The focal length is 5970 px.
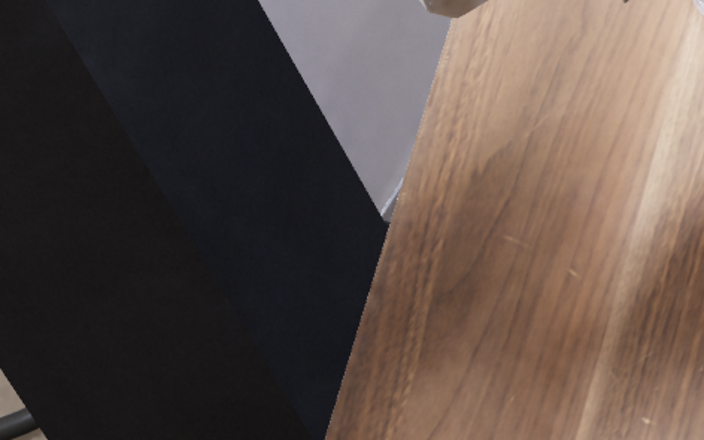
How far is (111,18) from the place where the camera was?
8.809 feet

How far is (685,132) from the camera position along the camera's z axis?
2.374 meters

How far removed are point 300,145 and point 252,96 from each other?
55 millimetres

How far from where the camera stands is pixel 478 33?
96.59 inches

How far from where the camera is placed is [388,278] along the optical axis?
238.2 cm

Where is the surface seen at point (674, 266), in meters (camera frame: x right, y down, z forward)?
(0.126, 0.018, 2.329)

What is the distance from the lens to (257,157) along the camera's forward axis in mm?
2813

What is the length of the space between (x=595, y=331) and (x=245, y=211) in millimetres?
500

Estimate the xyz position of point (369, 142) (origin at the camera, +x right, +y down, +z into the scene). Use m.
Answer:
(0.010, -0.044, 3.404)

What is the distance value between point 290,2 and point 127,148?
2.059ft

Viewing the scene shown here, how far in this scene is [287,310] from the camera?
9.297 feet

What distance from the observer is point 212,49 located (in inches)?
109.31

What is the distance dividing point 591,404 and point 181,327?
53.4 cm

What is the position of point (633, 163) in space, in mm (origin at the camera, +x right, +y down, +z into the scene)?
(112, -23, 2373)

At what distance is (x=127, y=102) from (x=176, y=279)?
0.376 feet

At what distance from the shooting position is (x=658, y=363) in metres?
2.299

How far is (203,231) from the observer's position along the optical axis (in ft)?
9.048
